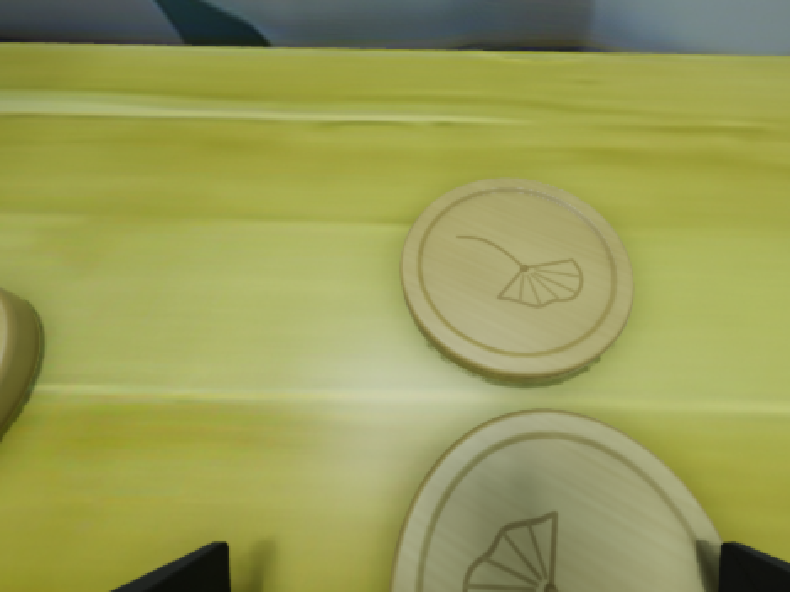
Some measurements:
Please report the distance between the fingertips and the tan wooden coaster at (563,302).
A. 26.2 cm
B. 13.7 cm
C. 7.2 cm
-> C
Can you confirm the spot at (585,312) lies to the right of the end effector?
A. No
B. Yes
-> B
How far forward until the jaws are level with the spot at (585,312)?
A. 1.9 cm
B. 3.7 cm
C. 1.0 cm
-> B
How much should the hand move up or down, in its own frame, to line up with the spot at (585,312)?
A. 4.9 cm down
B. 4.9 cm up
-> B
